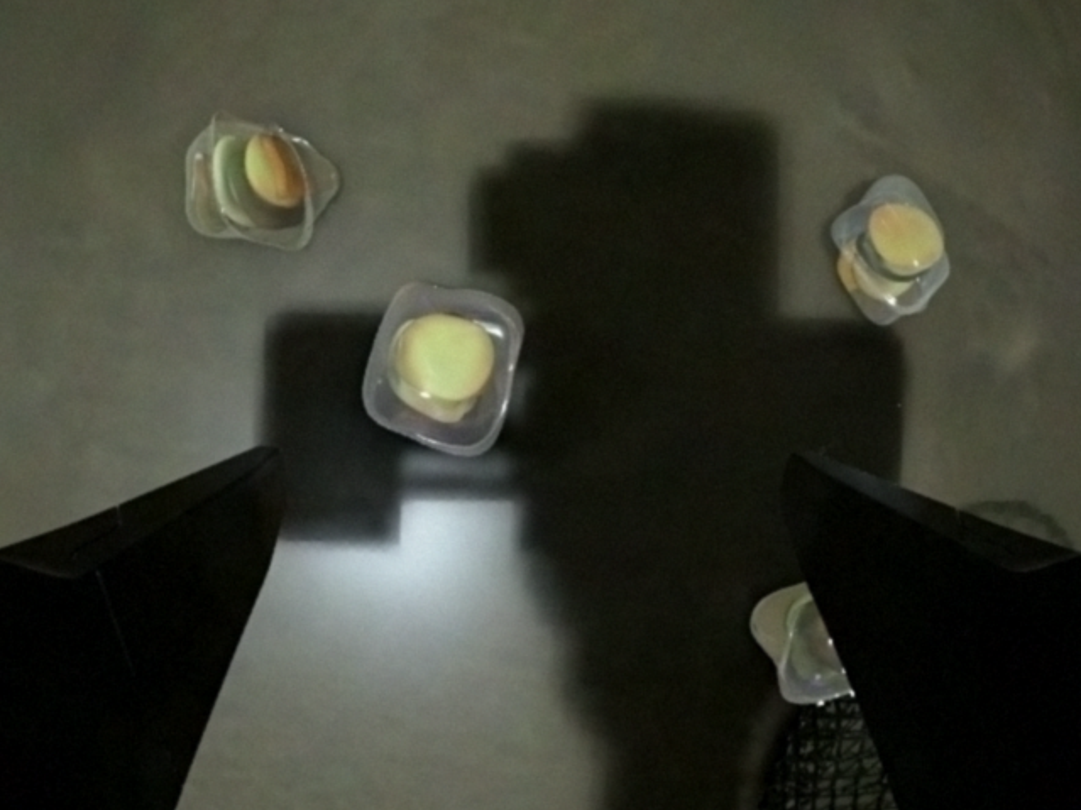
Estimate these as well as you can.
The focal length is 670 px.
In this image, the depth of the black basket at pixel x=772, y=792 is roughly 17.2 centimetres.
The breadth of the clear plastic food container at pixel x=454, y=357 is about 3.9 centimetres.
